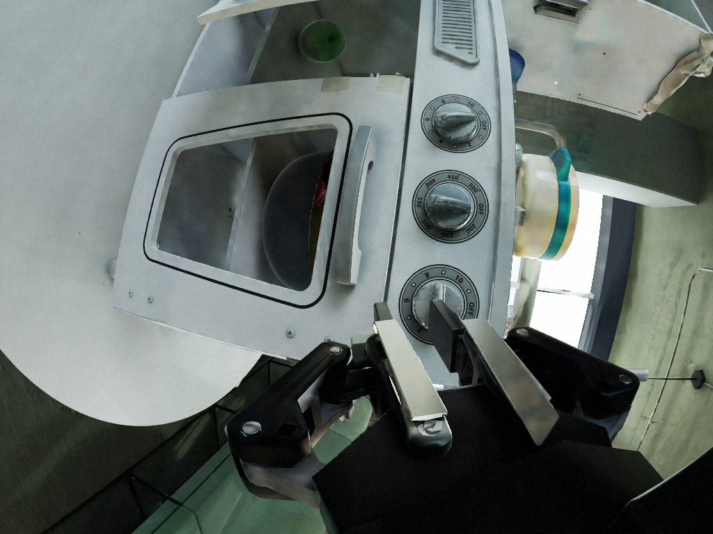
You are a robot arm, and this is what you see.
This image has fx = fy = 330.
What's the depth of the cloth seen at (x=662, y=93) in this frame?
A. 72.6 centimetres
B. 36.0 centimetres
B.
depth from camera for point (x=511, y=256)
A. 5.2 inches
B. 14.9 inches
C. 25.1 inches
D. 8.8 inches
D.
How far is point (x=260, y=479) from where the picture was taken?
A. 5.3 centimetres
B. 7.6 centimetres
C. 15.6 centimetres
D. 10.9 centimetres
B.
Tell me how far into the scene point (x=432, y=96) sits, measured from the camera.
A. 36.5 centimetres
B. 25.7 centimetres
B.
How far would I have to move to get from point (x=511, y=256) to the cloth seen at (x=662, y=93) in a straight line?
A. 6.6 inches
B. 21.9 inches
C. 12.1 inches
B.
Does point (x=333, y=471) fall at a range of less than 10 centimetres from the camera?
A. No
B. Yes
B.
